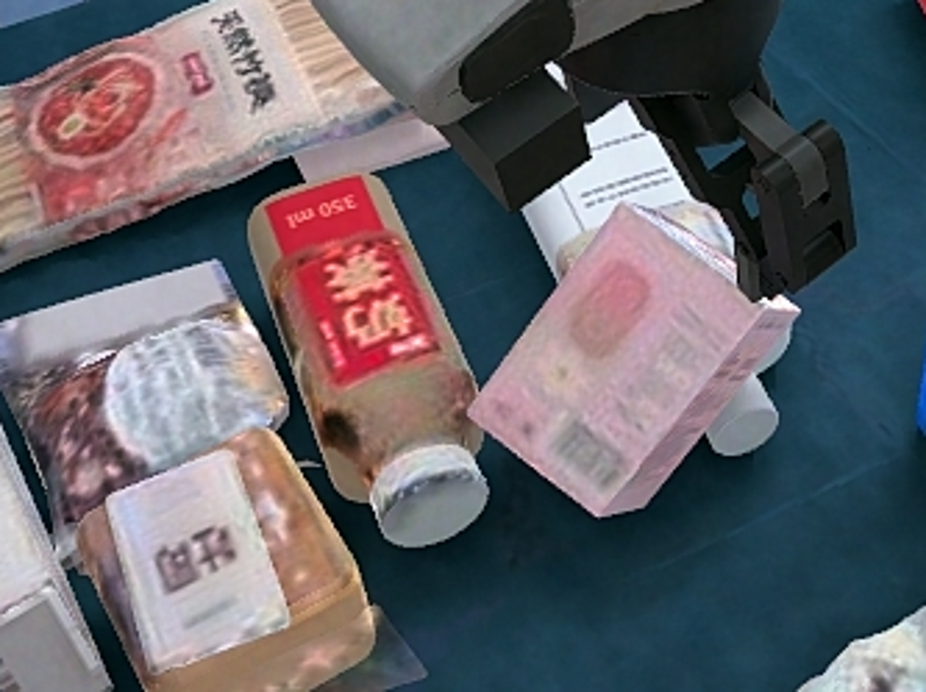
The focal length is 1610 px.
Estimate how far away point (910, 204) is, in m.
0.722
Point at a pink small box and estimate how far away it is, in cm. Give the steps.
Pixel: (604, 343)
Edges: (545, 476), (714, 250)
Span in the image = √((714 − 545)² + (476 − 250)²) = 282 px
Physical span ≈ 10.1 cm
Distance from the camera = focal length × physical span ÷ span in the image = 1610 × 10.1 ÷ 282 = 57.7 cm
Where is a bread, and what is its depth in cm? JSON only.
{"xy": [243, 554], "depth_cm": 53.9}
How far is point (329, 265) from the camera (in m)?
0.621
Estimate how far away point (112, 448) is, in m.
0.614
